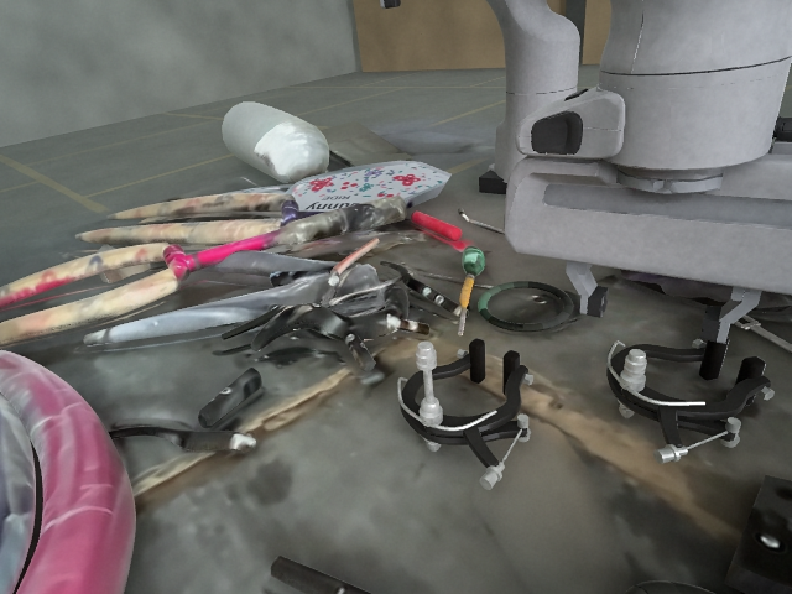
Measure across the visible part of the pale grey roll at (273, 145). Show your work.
Actual span ≈ 14.5 cm
Opposite edges: (261, 171), (290, 113)
Apparent span = √((290 − 261)² + (171 − 113)²) = 65 px
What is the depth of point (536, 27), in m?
0.710
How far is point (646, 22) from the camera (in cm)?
23.4
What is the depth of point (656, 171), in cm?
26.7
